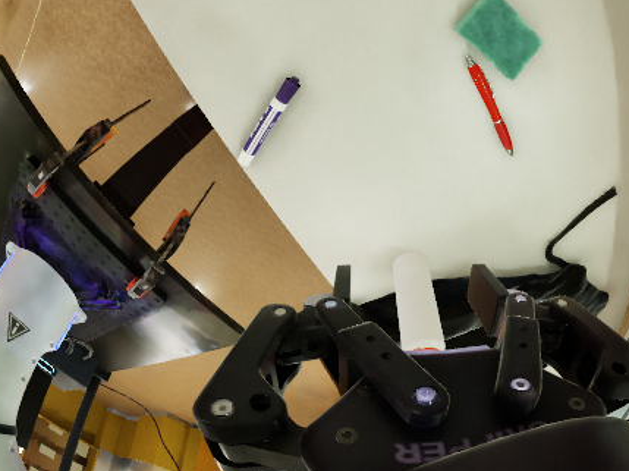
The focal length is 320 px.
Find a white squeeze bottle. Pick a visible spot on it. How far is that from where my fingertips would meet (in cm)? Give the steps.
Where the fingertips would meet: pixel (409, 277), depth ~ 16.8 cm
White squeeze bottle: pixel (417, 313), depth ~ 36.9 cm
Ahead = object depth - fingertip depth = 36.9 - 16.8 = 20.1 cm
Right of the fingertips ~ 4.5 cm
Down from the fingertips ~ 7.3 cm
Distance = sqrt(ahead**2 + right**2 + down**2) = sqrt(20.1**2 + 4.5**2 + 7.3**2) = 21.9 cm
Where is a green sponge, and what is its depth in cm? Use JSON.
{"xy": [483, 21], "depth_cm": 24.8}
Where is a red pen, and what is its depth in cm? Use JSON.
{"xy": [472, 68], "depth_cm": 28.5}
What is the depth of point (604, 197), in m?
0.385
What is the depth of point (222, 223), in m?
1.380
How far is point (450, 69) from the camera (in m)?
0.299
